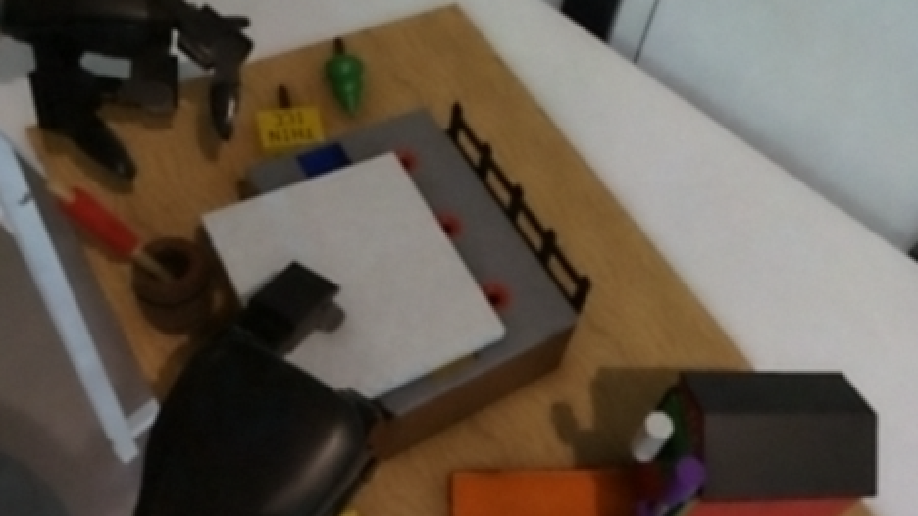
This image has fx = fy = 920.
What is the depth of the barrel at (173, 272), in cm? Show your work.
Real size ≈ 6.0 cm
Edges: (173, 237), (173, 335)
Size in the image = 335 − 237 = 98 px
Distance = focal length × real size ÷ size in the image = 920 × 6.0 ÷ 98 = 56.3 cm
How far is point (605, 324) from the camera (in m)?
0.62
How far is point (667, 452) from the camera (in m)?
0.47
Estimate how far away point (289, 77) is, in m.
0.69
